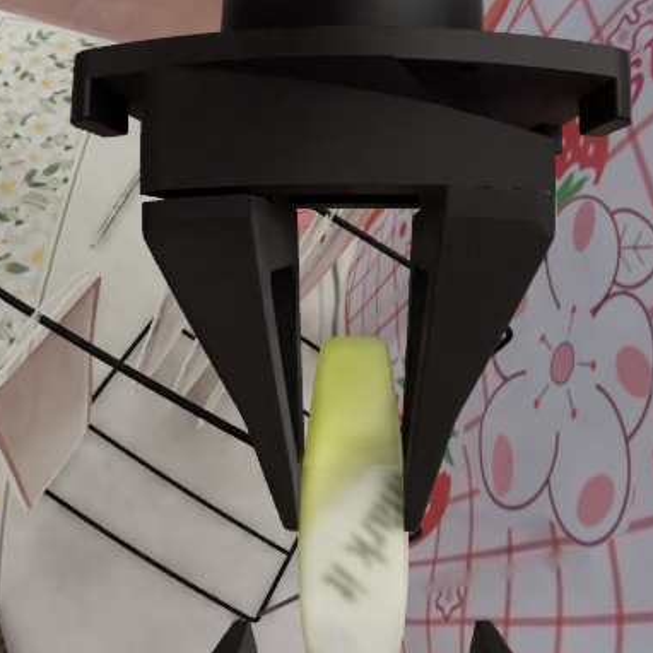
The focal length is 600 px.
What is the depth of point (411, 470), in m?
0.123
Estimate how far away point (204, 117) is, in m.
0.089
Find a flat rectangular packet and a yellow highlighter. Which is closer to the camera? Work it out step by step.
Flat rectangular packet: pixel (53, 417), depth: about 30.2 cm
Yellow highlighter: pixel (341, 539), depth: about 13.3 cm
Depths: 13.3 < 30.2
Closer to the camera: yellow highlighter
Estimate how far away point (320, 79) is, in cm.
8.9
